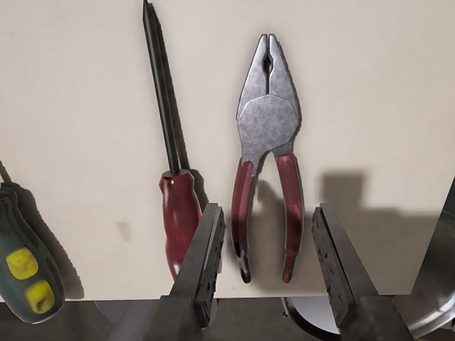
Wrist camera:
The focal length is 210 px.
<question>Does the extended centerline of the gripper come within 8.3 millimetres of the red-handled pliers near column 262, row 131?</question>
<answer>no</answer>
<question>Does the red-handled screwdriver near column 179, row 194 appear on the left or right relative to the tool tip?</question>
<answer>left</answer>
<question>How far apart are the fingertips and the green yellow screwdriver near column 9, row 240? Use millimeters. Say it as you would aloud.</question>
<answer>one hundred ninety millimetres</answer>
